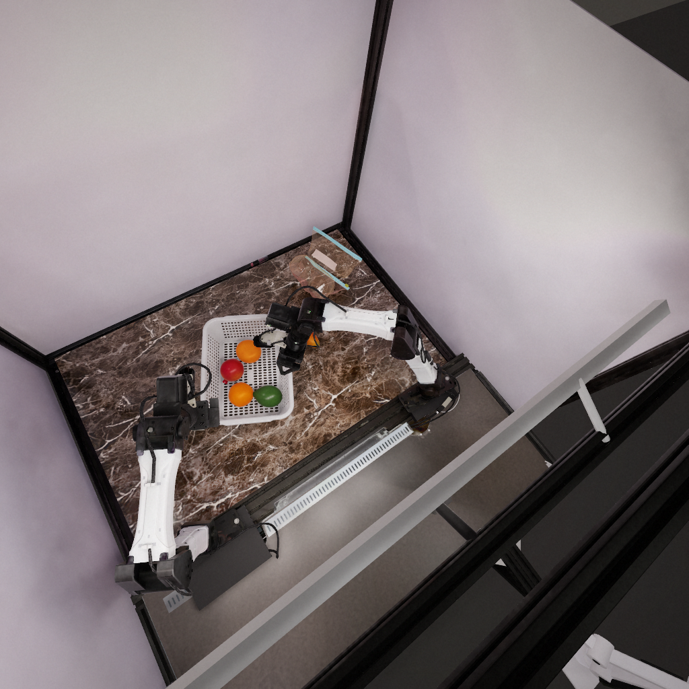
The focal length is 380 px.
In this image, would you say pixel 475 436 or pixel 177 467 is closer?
pixel 177 467

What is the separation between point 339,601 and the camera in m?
1.028

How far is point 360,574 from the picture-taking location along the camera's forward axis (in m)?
1.059

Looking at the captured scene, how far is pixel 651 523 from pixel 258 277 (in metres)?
1.326

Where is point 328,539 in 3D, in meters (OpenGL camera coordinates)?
(-0.045, -0.557, -1.087)

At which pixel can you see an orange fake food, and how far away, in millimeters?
[245, 392], 1162 millimeters

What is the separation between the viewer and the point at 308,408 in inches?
48.91

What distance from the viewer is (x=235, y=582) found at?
1.006 metres

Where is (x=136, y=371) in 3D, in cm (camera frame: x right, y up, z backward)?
(-67.2, -8.8, -123.0)

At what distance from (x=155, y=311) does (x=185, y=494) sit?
2.135 ft

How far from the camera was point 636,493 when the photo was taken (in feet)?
1.026

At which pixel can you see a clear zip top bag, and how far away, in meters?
[319,278], 1.312 meters

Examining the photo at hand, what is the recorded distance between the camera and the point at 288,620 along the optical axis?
1.208 ft

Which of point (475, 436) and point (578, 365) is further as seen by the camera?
point (475, 436)

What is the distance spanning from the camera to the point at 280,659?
962mm

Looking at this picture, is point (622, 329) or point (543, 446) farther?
point (543, 446)

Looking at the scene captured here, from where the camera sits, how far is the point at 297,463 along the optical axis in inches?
45.93

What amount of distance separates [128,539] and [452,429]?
40.46 inches

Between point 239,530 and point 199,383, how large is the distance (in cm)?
46.8
